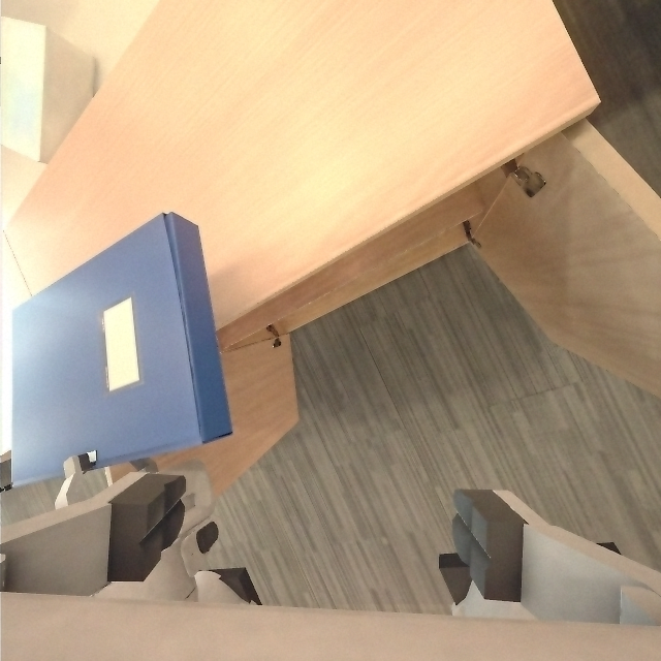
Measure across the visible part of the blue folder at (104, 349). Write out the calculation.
Real size ≈ 23.3 cm
Edge pixels: (89, 260), (123, 462)
Size in pixels = √((123 − 89)² + (462 − 260)²) = 205 px
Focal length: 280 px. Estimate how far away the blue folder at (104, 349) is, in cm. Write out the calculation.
Distance = focal length × real size ÷ size in pixels = 280 × 23.3 ÷ 205 = 31.8 cm
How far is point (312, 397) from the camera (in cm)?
140.5
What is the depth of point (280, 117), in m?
0.327
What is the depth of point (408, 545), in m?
1.331
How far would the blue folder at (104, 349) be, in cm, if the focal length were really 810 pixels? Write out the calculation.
Distance = focal length × real size ÷ size in pixels = 810 × 23.3 ÷ 205 = 92.1 cm
